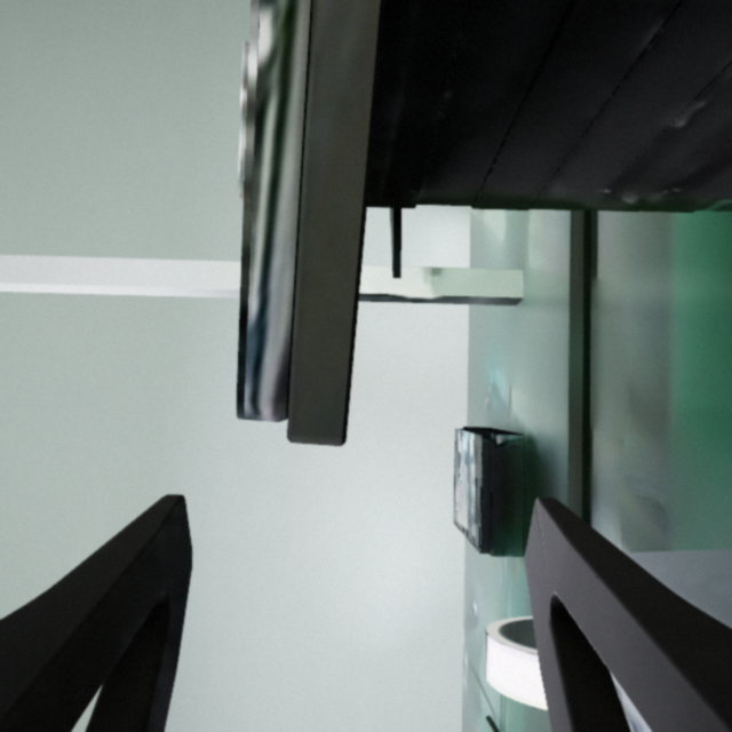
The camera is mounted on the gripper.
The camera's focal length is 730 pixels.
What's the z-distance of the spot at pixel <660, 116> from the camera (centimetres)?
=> Its depth is about 25 centimetres.
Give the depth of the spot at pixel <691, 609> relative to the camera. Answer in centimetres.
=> 8 centimetres.
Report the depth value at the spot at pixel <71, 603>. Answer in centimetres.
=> 8 centimetres.
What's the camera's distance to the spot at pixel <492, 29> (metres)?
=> Roughly 0.21 metres.
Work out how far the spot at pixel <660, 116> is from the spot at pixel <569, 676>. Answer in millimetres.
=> Somewhere around 211 millimetres.
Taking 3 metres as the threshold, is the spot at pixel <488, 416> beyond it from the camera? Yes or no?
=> no
